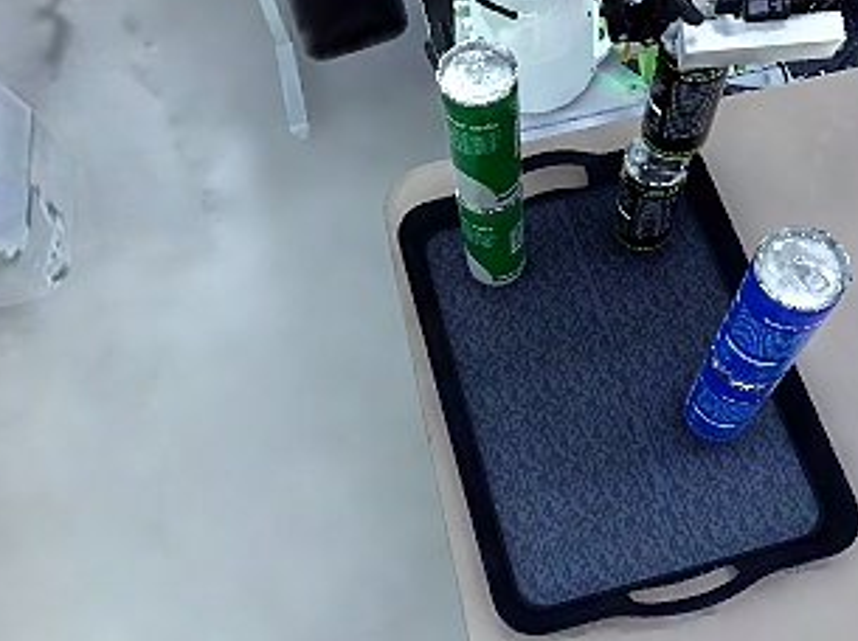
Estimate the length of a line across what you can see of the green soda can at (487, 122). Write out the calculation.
Physical size ≈ 5.0 cm
Endpoints: (444, 127), (519, 120)
Apparent size = √((519 - 444)² + (127 - 120)²) = 75 px
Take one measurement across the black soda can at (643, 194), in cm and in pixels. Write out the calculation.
Physical size ≈ 4.9 cm
Endpoints: (619, 188), (677, 204)
Apparent size = √((677 - 619)² + (204 - 188)²) = 60 px
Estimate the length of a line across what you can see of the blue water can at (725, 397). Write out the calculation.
Physical size ≈ 4.9 cm
Endpoints: (693, 382), (756, 412)
Apparent size = √((756 - 693)² + (412 - 382)²) = 70 px
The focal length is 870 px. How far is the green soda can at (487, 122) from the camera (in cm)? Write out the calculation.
Depth = focal length × physical size / apparent size = 870 × 5.0 / 75 = 58.0 cm
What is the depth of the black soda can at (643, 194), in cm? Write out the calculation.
Depth = focal length × physical size / apparent size = 870 × 4.9 / 60 = 71.0 cm
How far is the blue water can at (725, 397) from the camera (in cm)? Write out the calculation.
Depth = focal length × physical size / apparent size = 870 × 4.9 / 70 = 60.9 cm
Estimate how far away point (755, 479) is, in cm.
69.8
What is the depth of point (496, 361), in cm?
75.9
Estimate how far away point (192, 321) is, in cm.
183.8
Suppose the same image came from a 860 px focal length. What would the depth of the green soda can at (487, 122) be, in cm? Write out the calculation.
Depth = focal length × physical size / apparent size = 860 × 5.0 / 75 = 57.3 cm
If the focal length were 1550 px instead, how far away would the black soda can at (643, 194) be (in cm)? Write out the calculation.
Depth = focal length × physical size / apparent size = 1550 × 4.9 / 60 = 126.6 cm
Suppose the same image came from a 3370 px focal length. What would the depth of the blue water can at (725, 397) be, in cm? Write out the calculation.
Depth = focal length × physical size / apparent size = 3370 × 4.9 / 70 = 235.9 cm
